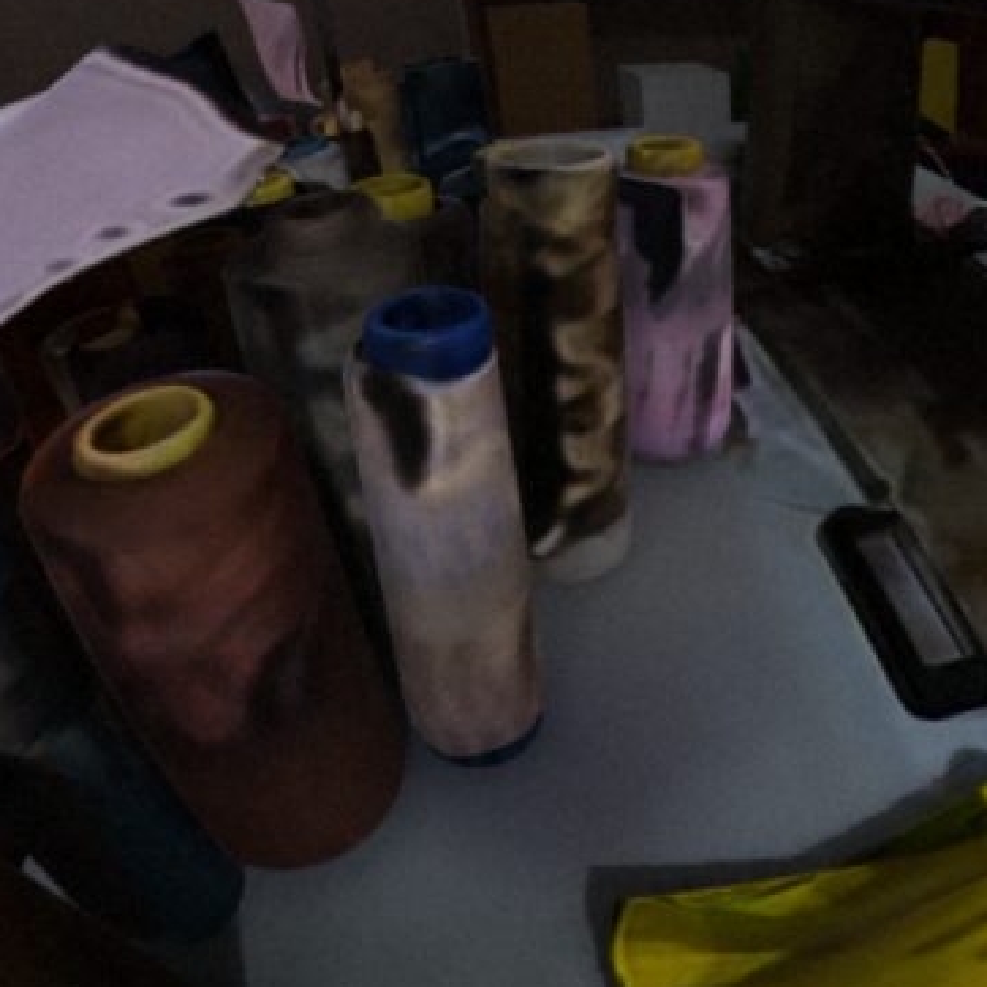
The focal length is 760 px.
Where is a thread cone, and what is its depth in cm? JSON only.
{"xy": [463, 488], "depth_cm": 12.5}
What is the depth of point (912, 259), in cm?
33.7
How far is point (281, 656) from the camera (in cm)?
11.6
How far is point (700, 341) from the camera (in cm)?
22.0
